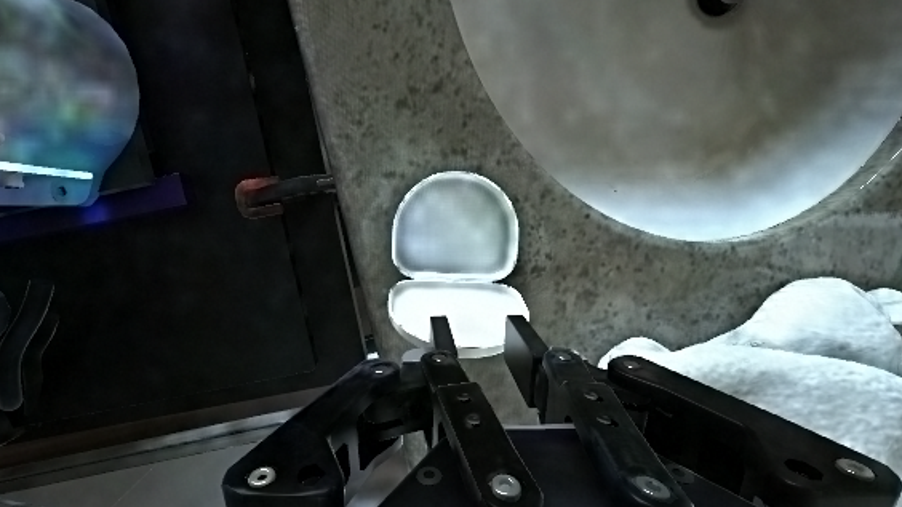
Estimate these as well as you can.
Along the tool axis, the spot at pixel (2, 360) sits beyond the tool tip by 5 inches.
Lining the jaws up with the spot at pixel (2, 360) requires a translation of 14 inches to the left and 3 inches down.
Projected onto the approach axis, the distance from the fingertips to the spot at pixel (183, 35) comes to 9 inches.
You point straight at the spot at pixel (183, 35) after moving 9 inches to the left and 7 inches up.
